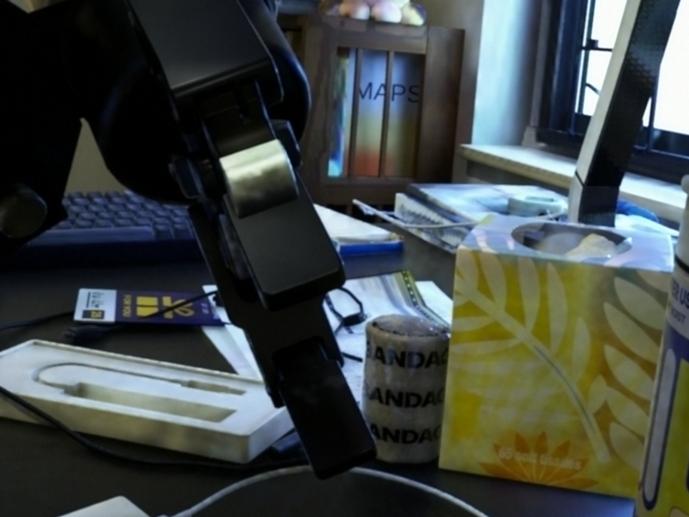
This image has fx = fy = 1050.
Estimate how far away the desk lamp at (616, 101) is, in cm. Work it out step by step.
Physical span ≈ 4.3 cm
Edge pixels: (598, 96), (645, 110)
Apparent span = √((645 - 598)² + (110 - 96)²) = 49 px
Depth = focal length · physical span / apparent span = 1050 · 4.3 / 49 = 92.1 cm
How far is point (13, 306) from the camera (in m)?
0.849
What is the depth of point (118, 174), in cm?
35.5
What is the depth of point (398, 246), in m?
1.145
